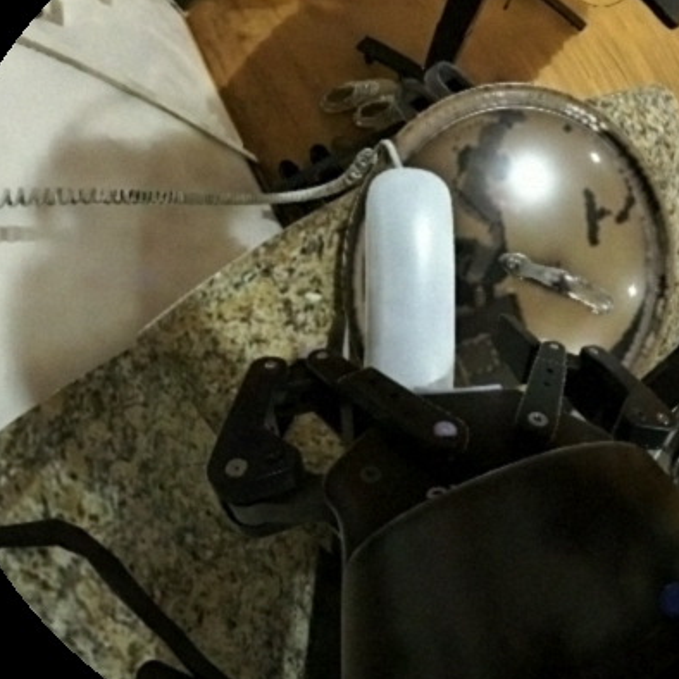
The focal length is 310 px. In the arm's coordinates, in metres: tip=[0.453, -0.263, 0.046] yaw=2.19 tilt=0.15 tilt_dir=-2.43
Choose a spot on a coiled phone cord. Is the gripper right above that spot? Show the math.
Coiled phone cord: pixel (192, 197)
Spot straight below the gripper: (415, 313)
Error right in the image: about -0.223 m
Error up in the image: about 0.101 m
Image right, in the arm's axes = (cos(yaw), sin(yaw)) = (cos(2.19), sin(2.19)) = (-0.580, 0.814)
Image up, in the arm's axes = (-sin(yaw), cos(yaw)) = (-0.814, -0.580)
Move = error right * image right + error up * image up = -0.223 * (-0.580, 0.814) + 0.101 * (-0.814, -0.580) = (0.047, -0.240) m
Target = tip + move = (0.453, -0.263) + (0.047, -0.240) = (0.500, -0.503) m
Length of the move = sqrt(0.047^2 + (-0.240)^2) = 0.245 m
Lined up (within 0.02 m)? 0.245 >= 0.02, so no
